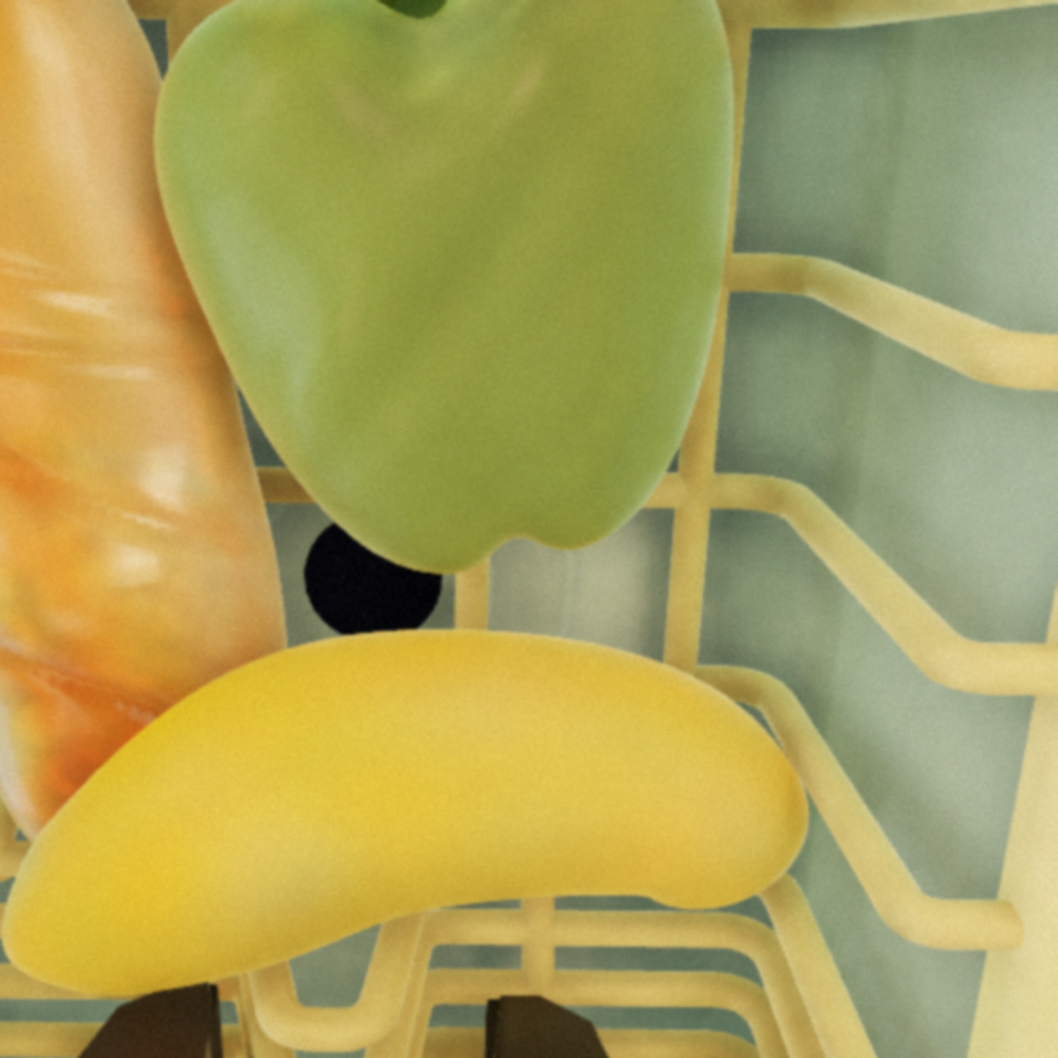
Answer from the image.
> Order the yellow toy banana at (648, 781) and the green pepper at (494, 250) by distance to the camera: which is closest? Format: JSON
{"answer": "green pepper"}
> What width must the gripper clear to close on the yellow toy banana at (648, 781)? (in centimetres) Format: JSON
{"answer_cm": 2.7}
> The yellow toy banana at (648, 781), length end to end? (in centimetres) Format: JSON
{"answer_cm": 7.4}
